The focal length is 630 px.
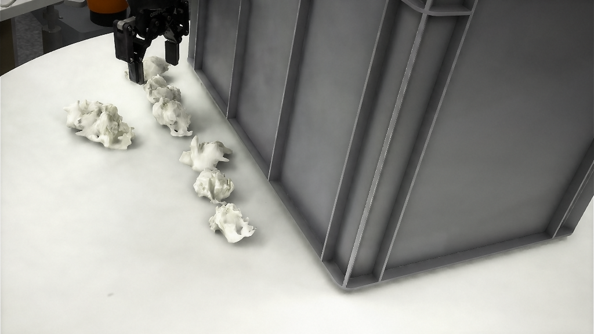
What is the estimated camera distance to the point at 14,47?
140.8cm

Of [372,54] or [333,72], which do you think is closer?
[372,54]

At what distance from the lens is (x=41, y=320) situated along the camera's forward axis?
0.645 m

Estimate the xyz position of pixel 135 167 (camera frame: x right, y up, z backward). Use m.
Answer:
(-0.222, -0.001, -0.872)

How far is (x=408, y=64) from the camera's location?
0.571m

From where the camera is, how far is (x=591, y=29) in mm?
665

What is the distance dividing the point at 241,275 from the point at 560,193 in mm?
437

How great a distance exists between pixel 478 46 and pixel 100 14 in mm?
2164

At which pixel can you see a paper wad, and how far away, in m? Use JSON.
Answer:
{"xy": [111, 123], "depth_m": 0.898}

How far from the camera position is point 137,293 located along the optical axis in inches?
27.34

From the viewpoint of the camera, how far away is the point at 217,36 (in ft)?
3.335

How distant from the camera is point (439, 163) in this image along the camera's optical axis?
69.2 cm

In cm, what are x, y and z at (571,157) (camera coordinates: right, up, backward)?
(34.7, 1.2, -80.1)

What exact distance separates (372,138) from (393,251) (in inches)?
6.60

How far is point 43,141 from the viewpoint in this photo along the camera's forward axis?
2.909 ft

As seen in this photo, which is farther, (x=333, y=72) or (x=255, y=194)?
(x=255, y=194)

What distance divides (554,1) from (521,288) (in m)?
0.368
